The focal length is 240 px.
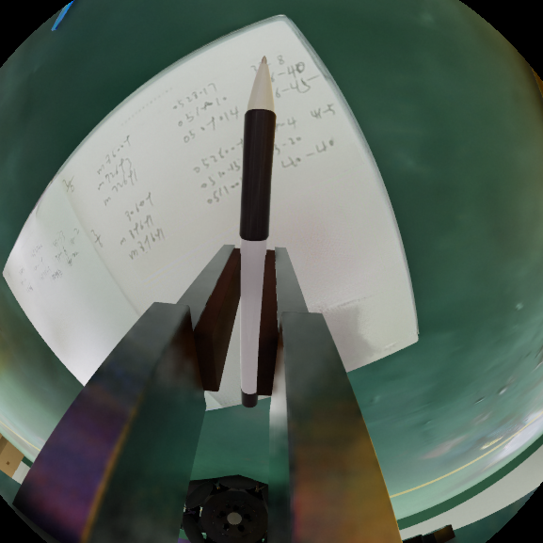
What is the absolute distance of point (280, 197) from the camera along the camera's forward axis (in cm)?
10.1

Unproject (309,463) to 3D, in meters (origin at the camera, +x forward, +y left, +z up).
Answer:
(0.013, -0.003, -0.014)

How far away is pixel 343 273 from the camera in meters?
0.115

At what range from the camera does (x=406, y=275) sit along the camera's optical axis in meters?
0.115

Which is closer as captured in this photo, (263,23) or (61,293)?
(263,23)

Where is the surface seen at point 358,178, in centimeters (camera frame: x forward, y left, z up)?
(9.7, -4.0, 4.3)

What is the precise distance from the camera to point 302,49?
0.073 m

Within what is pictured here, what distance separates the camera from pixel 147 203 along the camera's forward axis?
0.101m

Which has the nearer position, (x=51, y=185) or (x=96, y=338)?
(x=51, y=185)

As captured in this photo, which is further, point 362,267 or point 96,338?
point 96,338

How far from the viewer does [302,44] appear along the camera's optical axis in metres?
0.072

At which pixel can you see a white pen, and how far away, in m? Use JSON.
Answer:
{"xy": [260, 133], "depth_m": 0.055}

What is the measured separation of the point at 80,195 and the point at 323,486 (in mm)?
151

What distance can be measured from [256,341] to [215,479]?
0.341m

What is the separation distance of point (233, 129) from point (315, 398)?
0.340 ft

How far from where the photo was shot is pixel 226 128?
89 millimetres

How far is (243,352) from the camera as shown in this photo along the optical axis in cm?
8.5

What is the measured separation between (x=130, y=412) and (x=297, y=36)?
0.443 ft
